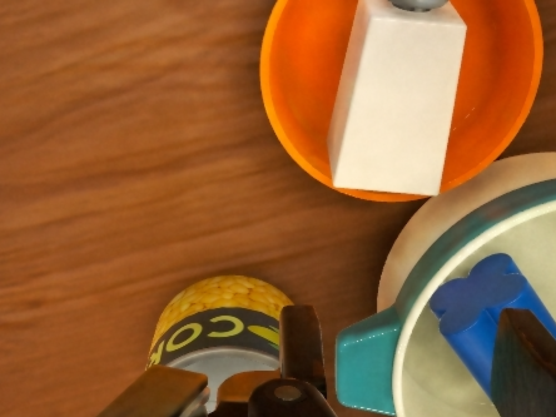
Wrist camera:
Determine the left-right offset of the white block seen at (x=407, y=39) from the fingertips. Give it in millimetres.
Right by 11 mm
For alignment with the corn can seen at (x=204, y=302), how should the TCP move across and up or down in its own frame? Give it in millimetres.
Left by 53 mm, then down by 34 mm
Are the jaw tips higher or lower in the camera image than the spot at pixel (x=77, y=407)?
Higher
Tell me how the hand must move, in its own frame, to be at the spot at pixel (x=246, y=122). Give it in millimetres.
Left by 37 mm, then up by 30 mm, then forward by 124 mm
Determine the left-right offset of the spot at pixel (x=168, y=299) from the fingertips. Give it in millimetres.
Left by 69 mm
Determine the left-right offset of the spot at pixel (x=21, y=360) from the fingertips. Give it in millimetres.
Left by 131 mm
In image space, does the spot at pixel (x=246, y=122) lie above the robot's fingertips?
Yes
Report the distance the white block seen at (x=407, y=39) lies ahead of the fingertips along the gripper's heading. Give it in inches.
About 3.0 in
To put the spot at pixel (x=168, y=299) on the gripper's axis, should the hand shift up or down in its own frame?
Down
